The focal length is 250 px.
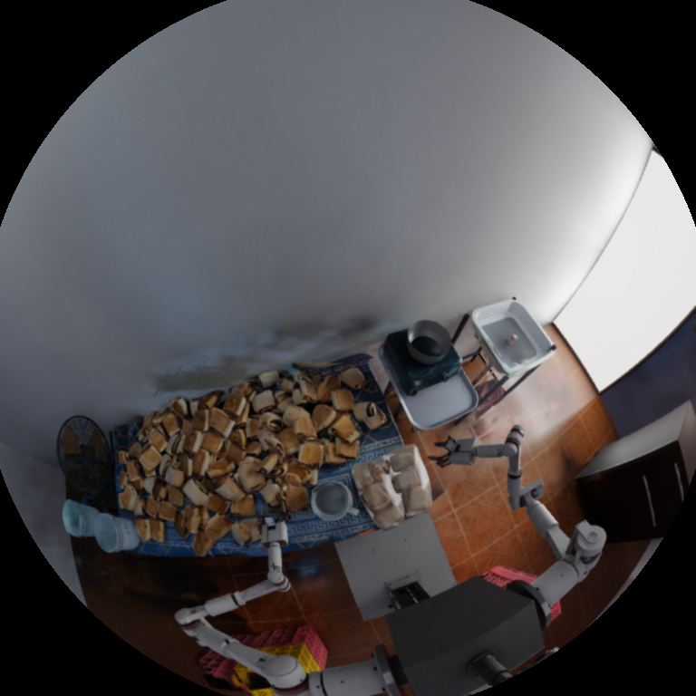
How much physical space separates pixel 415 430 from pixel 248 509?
123.8 cm

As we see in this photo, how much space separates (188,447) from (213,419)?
0.189 meters

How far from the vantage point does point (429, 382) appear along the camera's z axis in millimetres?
1141

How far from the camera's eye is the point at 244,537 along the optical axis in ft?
2.584

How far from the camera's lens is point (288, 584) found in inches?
20.55

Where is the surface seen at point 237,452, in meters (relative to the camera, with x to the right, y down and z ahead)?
(-0.486, 0.462, 0.985)

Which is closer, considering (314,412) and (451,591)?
(451,591)

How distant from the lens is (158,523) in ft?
2.558

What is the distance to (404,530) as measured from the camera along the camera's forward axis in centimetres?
112.0

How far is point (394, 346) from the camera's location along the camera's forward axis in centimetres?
118.7

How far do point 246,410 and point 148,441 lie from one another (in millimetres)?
642

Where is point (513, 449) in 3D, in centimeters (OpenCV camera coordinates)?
(44.5, 27.2, 54.5)

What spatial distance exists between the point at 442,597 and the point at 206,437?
1118mm

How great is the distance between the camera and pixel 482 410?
1692 mm

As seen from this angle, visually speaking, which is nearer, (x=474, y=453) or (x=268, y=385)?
(x=474, y=453)

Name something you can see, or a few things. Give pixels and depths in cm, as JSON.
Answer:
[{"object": "pink crate", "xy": [306, 633], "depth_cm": 85.9}, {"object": "grey round container", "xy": [416, 332], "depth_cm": 120.5}, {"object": "steel jug", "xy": [333, 494], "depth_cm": 97.4}, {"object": "grey tray", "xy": [453, 393], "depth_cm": 115.8}]

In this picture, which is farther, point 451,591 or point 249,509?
point 249,509

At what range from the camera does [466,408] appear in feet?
3.645
